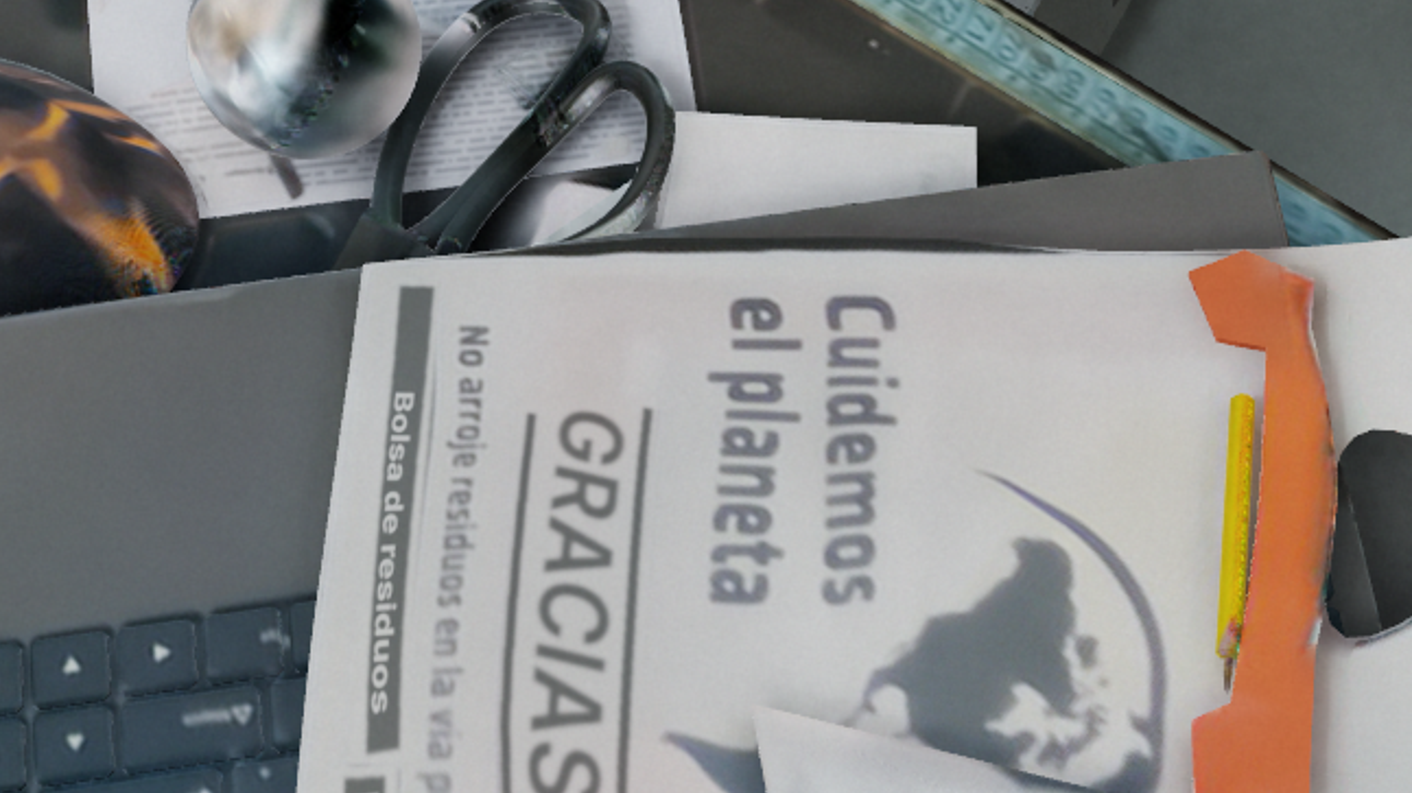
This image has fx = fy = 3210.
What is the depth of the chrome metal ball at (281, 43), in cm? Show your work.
Actual span ≈ 5.6 cm
Edges: (186, 43), (421, 43)
Span in pixels = 421 - 186 = 235 px
Distance from the camera = focal length × actual span / span in pixels = 3210 × 5.6 / 235 = 76.5 cm
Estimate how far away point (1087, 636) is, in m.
0.713
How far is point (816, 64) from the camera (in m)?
0.826
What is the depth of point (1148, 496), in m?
0.732
